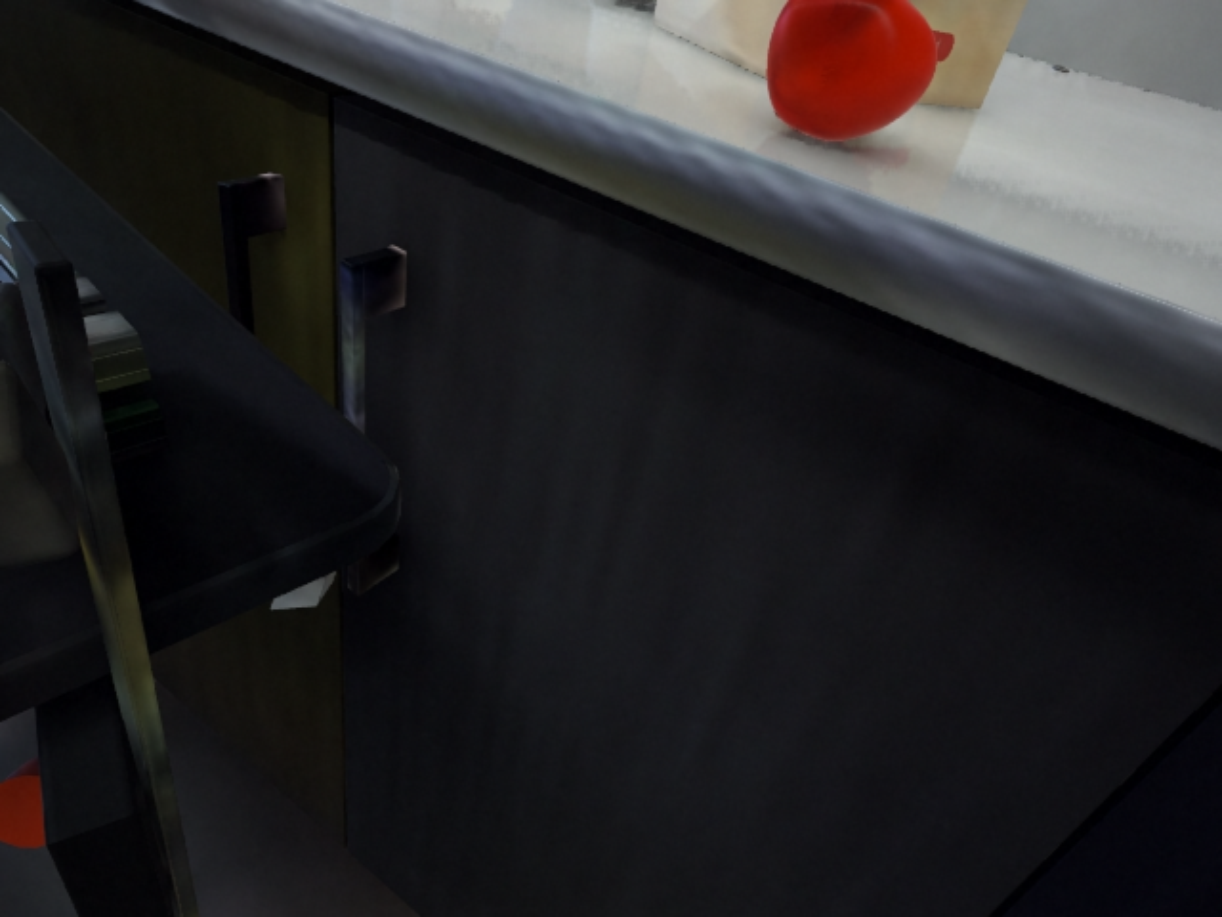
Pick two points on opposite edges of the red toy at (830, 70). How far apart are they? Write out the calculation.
Actual size ≈ 5.7 cm
Opposite edges: (766, 70), (935, 70)
Size in pixels = 935 − 766 = 169 px
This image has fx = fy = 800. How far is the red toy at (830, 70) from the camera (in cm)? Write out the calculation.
Depth = focal length × actual size / size in pixels = 800 × 5.7 / 169 = 27.0 cm
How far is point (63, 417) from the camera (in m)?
0.138
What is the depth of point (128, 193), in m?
0.517
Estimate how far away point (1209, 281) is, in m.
0.246
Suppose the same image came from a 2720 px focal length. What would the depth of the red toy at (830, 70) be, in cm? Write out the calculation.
Depth = focal length × actual size / size in pixels = 2720 × 5.7 / 169 = 91.7 cm
